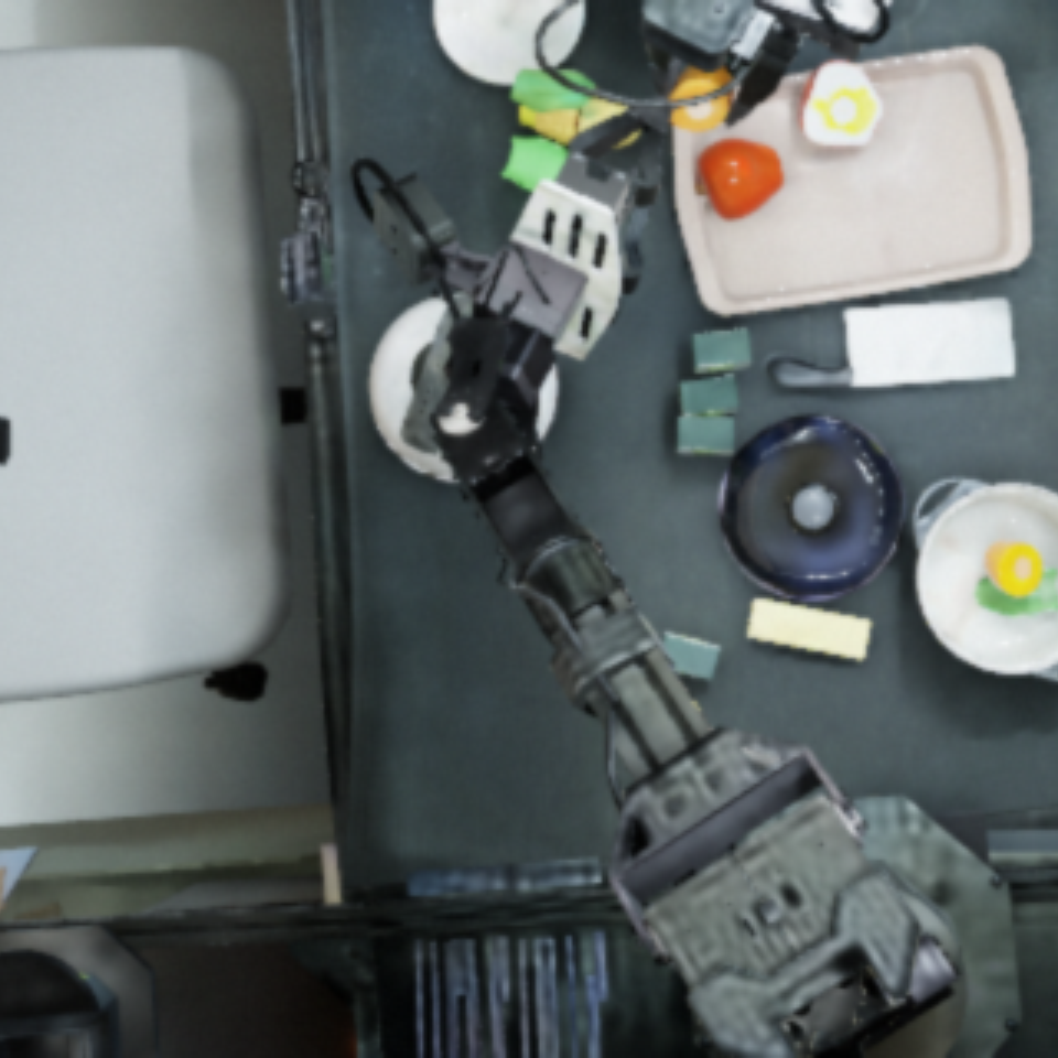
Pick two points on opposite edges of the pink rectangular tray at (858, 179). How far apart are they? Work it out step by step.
True size ≈ 22.5 cm
Opposite edges: (678, 209), (1024, 152)
Size in pixels = sqrt((1024 - 678)^2 + (209 - 152)^2) = 351 px
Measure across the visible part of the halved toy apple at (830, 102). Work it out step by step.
True size ≈ 5.5 cm
Opposite edges: (796, 102), (879, 102)
Size in pixels = 879 - 796 = 83 px
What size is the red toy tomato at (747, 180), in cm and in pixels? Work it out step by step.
True size ≈ 5.4 cm
Opposite edges: (701, 180), (782, 180)
Size in pixels = 782 - 701 = 81 px
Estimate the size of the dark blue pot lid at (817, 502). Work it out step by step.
True size ≈ 12.0 cm
Opposite edges: (747, 573), (878, 441)
Size in pixels = sqrt((878 - 747)^2 + (573 - 441)^2) = 186 px
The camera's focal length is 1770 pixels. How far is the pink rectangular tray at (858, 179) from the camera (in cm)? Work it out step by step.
Distance from the camera = focal length * true size / size in pixels = 1770 * 22.5 / 351 = 113.5 cm
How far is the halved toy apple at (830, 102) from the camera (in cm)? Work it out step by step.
Distance from the camera = focal length * true size / size in pixels = 1770 * 5.5 / 83 = 117.3 cm
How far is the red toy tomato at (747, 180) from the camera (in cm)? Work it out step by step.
Distance from the camera = focal length * true size / size in pixels = 1770 * 5.4 / 81 = 118.0 cm
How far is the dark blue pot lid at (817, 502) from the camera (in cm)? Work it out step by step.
Distance from the camera = focal length * true size / size in pixels = 1770 * 12.0 / 186 = 114.2 cm
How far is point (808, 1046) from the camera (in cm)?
69.3
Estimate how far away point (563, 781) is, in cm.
116.7
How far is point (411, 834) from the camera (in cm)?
117.3
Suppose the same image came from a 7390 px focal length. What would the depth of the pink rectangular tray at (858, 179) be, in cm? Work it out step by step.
Distance from the camera = focal length * true size / size in pixels = 7390 * 22.5 / 351 = 473.7 cm
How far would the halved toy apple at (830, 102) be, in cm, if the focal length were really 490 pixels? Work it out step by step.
Distance from the camera = focal length * true size / size in pixels = 490 * 5.5 / 83 = 32.5 cm
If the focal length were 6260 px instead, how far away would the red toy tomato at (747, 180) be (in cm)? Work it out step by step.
Distance from the camera = focal length * true size / size in pixels = 6260 * 5.4 / 81 = 417.3 cm
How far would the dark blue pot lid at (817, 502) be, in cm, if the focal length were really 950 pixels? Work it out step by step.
Distance from the camera = focal length * true size / size in pixels = 950 * 12.0 / 186 = 61.3 cm
